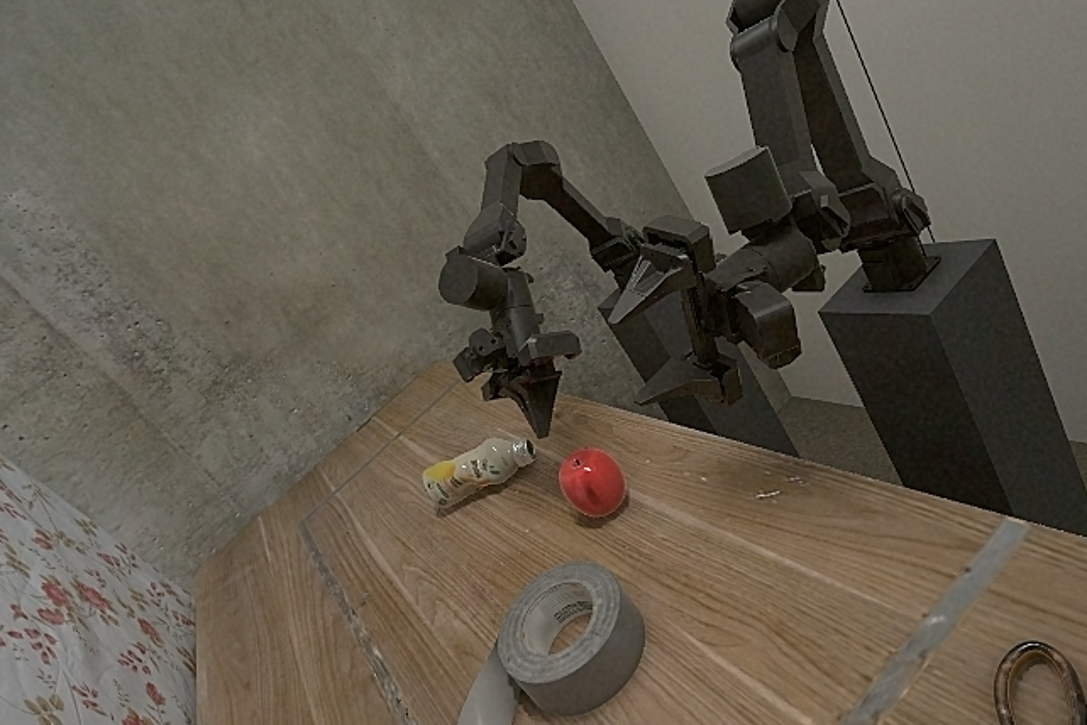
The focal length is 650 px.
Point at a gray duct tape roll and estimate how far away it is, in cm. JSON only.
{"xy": [552, 598], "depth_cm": 65.2}
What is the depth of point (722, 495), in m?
0.681
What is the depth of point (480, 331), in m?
0.736
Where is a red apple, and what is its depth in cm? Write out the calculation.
Location: (596, 493)
Opposite edges: (577, 451), (608, 513)
Apparent span = √((608 - 577)² + (513 - 451)²) = 69 px
Physical span ≈ 7.8 cm
Distance from the camera = focal length × physical span / apparent span = 650 × 7.8 / 69 = 73.5 cm
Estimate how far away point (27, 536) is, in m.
1.022
